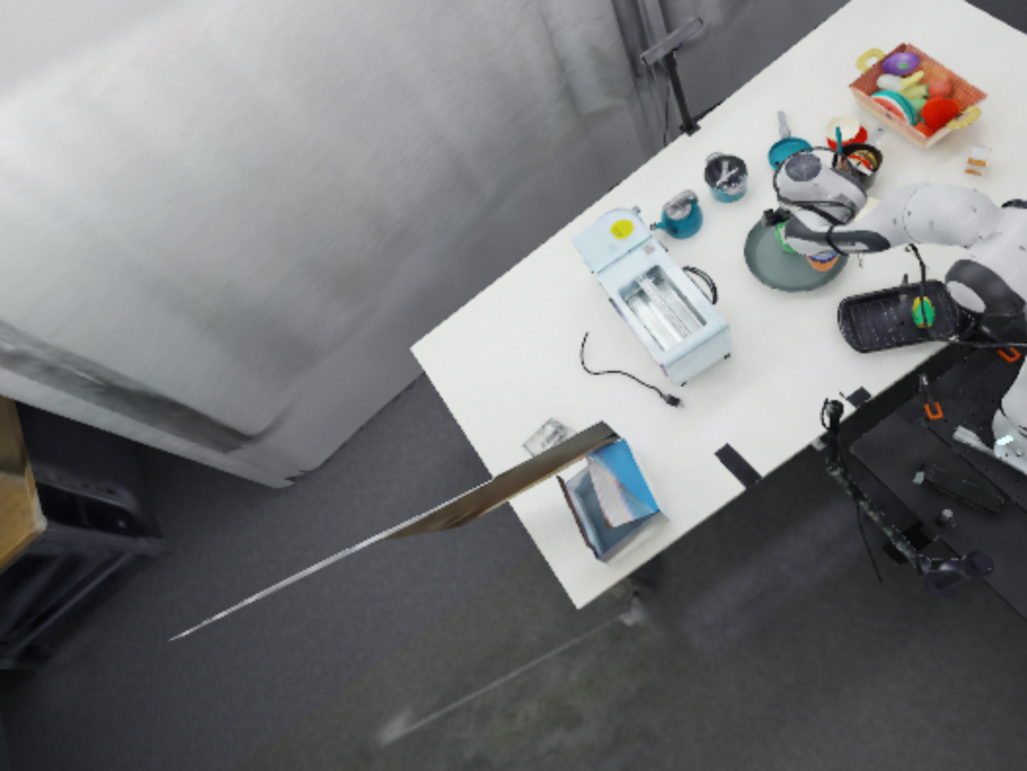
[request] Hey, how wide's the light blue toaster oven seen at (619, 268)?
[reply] It measures about 0.22m.
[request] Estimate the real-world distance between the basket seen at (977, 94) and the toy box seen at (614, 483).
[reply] Around 1.33m.
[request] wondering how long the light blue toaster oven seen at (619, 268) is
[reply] About 0.48m, I think.
